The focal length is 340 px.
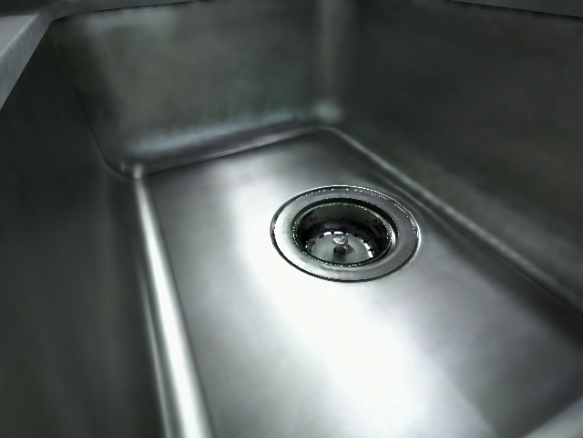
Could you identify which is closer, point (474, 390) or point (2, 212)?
point (2, 212)

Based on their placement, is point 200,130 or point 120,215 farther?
point 200,130

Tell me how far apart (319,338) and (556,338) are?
0.132 meters

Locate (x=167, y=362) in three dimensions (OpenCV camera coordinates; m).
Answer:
(-0.068, 0.078, 0.187)

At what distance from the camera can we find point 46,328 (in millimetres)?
105

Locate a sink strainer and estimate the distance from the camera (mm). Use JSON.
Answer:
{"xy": [322, 230], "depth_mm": 317}

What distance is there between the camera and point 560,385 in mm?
172

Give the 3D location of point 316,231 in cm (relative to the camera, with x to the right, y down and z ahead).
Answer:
(2.3, 1.1, 31.5)

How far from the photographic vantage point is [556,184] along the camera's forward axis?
0.732 ft

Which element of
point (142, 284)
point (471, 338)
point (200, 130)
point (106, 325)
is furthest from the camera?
point (200, 130)

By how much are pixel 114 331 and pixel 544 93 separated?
284mm

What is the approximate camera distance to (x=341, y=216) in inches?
12.53

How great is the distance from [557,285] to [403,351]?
0.378ft

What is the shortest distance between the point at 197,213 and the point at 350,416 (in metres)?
0.200

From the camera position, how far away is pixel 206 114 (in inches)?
14.92

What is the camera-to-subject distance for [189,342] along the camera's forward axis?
20.0 cm

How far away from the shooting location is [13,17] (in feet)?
0.652

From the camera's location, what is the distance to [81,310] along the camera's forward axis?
0.139 meters
